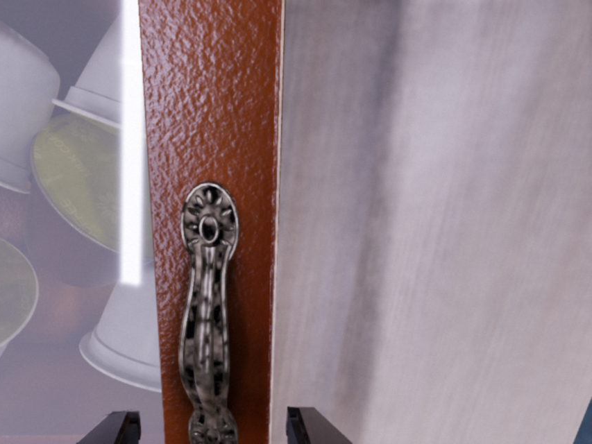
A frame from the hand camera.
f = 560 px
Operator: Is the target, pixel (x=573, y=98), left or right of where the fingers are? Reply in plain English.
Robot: To center on pixel (x=573, y=98), the arm must translate right.
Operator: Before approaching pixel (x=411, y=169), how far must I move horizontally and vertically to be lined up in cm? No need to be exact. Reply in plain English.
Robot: Relative to where the gripper currently aims, pixel (x=411, y=169) lies 6 cm right and 1 cm up.
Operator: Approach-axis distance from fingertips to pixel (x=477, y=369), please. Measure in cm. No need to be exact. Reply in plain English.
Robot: The forward distance from the fingertips along the tool axis to pixel (x=477, y=369) is 10 cm.
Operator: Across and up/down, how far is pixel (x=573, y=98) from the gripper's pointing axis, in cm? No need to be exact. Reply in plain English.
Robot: Aligning the claw with pixel (x=573, y=98) in the gripper's own frame takes 11 cm right and 3 cm up.
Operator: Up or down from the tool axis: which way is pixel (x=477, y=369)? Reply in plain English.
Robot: In gripper coordinates, pointing straight at pixel (x=477, y=369) requires the gripper to move down.
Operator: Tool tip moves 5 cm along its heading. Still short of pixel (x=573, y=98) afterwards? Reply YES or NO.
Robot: YES
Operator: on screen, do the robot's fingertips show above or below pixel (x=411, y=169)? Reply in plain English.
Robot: The robot's fingertips appear below pixel (x=411, y=169) in the frame.
